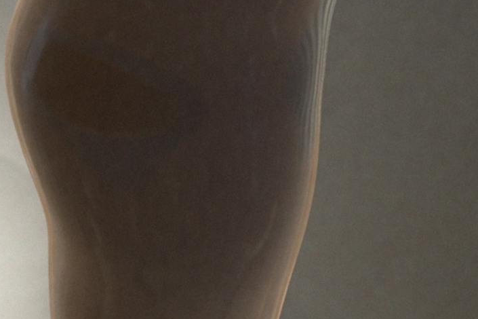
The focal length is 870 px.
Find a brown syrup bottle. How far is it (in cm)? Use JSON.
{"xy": [207, 49], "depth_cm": 17.2}
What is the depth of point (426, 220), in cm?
35.1
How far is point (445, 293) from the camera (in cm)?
32.3
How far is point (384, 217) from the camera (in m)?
0.352
